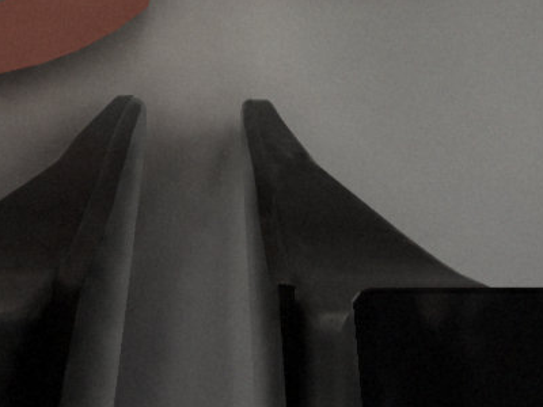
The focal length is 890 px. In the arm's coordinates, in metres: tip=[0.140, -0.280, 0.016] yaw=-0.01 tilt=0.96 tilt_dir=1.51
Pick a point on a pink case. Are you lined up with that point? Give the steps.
Pink case: pixel (95, 2)
Going straight down, the gripper lands at: (189, 81)
Error right in the picture ≈ -0.015 m
Error up in the picture ≈ 0.013 m
Picture right, in the arm's axes = (cos(yaw), sin(yaw)) = (cos(-0.01), sin(-0.01)) = (1.000, -0.010)
Picture up, in the arm's axes = (-sin(yaw), cos(yaw)) = (0.010, 1.000)
Move = error right * picture right + error up * picture up = -0.015 * (1.000, -0.010) + 0.013 * (0.010, 1.000) = (-0.015, 0.013) m
Goal = tip + move = (0.140, -0.280) + (-0.015, 0.013) = (0.125, -0.267) m
Distance to move = sqrt((-0.015)^2 + 0.013^2) = 0.01985 m
Lined up (within 0.02 m)? 0.01985 < 0.02, so yes
